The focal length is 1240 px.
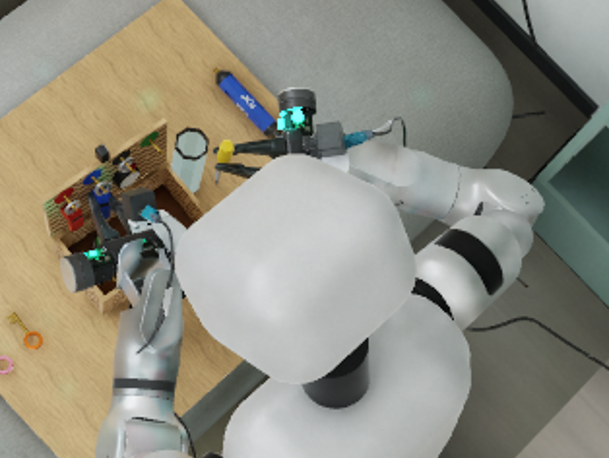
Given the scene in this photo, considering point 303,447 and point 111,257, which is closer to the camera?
point 303,447

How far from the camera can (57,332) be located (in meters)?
1.523

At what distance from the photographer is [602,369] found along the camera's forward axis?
6.713ft

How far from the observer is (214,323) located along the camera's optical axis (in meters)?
0.986

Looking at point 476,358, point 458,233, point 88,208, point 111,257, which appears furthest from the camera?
point 476,358

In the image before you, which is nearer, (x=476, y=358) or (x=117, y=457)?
(x=117, y=457)

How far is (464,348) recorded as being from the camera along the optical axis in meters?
1.166

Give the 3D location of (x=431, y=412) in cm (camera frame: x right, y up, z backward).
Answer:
(11.5, -16.7, -112.0)

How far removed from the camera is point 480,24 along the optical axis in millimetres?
2221

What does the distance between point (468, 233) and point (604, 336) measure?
92.4 cm

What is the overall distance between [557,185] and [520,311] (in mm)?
237

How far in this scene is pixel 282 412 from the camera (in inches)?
43.38

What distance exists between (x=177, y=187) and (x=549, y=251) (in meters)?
0.795

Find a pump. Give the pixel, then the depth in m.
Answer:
(229, 80), 1.646 m

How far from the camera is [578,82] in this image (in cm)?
216.3

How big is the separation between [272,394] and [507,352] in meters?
0.984

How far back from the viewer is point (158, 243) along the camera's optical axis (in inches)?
55.33

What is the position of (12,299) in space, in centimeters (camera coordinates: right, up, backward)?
(-35.4, -8.6, -152.8)
